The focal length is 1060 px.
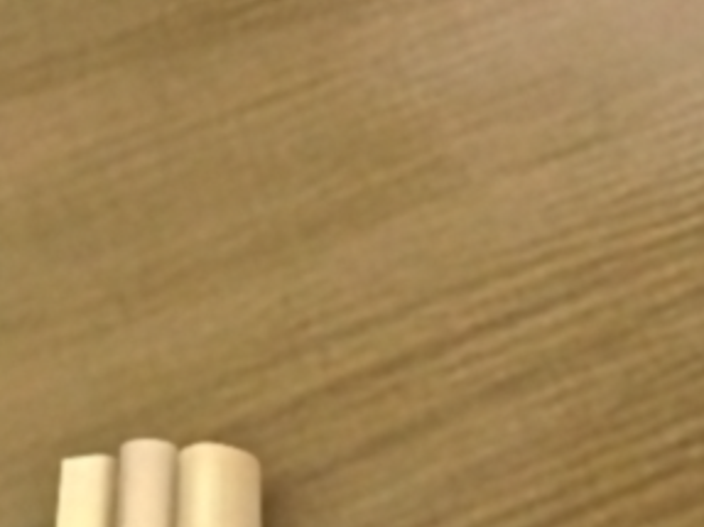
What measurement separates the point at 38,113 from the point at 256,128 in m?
0.05

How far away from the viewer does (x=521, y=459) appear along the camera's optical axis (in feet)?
0.66

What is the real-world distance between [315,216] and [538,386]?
0.178ft

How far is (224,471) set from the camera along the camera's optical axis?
0.16 meters

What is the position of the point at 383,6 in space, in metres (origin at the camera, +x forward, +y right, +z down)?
(0.248, 0.007, -0.060)

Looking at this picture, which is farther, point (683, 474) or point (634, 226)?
point (634, 226)

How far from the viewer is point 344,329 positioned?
0.680 ft

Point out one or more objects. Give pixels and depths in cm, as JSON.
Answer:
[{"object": "thin wooden stick", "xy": [148, 481], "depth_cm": 15.3}]

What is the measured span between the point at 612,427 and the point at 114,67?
12.7 centimetres

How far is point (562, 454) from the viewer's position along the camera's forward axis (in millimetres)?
202

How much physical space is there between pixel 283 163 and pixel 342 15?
1.72 inches

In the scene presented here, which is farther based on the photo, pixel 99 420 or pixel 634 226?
pixel 634 226

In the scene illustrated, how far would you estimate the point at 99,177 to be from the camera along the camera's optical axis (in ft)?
0.71

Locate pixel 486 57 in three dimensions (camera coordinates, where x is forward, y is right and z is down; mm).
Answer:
(244, 30, -47)

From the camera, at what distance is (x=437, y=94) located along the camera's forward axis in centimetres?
23.8

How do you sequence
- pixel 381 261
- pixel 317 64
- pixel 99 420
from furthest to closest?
1. pixel 317 64
2. pixel 381 261
3. pixel 99 420

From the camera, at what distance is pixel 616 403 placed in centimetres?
20.8

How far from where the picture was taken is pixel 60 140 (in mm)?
219
